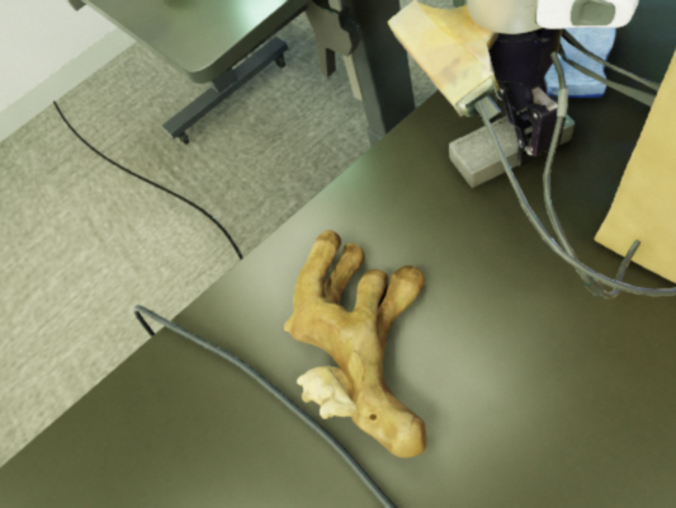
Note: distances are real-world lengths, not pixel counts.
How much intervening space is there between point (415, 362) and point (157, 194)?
4.873 ft

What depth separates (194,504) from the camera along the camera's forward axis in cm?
46.1

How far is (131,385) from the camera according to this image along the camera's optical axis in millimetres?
541

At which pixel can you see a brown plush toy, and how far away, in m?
[312,306], 0.475 m

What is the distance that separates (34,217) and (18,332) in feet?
1.582

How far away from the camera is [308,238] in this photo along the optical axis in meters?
0.579

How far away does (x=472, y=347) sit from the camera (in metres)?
0.468

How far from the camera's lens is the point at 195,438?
19.39 inches

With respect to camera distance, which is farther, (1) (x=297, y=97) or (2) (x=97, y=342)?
(1) (x=297, y=97)

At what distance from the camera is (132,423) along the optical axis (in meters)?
0.518

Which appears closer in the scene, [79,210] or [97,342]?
[97,342]

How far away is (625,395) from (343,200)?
1.158ft

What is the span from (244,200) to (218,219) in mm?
105

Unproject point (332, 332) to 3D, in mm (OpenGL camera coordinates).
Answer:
(-5, -73, -451)

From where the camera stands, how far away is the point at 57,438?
532 mm

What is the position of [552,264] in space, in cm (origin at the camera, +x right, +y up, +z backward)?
(21.6, -1.1, -48.9)

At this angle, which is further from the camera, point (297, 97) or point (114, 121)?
point (114, 121)

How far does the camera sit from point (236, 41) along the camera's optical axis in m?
0.544
